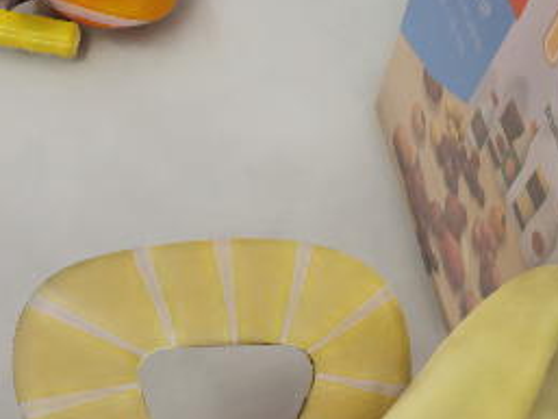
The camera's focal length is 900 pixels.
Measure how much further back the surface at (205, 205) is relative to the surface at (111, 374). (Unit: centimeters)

14.4

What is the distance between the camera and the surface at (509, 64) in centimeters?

23.6

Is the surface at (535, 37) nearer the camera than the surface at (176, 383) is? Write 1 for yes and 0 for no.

1

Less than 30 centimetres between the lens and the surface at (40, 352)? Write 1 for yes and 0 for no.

1

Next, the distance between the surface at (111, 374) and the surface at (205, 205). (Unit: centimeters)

14.8

